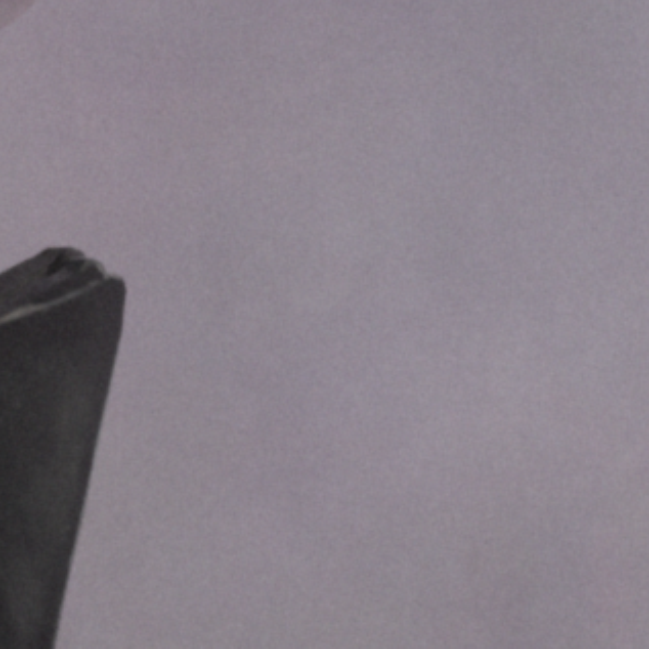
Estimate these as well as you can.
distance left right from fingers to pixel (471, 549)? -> Right by 0.043 meters
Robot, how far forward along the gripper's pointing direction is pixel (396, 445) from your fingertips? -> Around 0.169 meters
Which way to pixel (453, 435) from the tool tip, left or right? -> Right
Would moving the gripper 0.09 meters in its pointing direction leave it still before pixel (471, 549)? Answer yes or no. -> Yes
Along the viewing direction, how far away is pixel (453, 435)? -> Around 0.588 meters
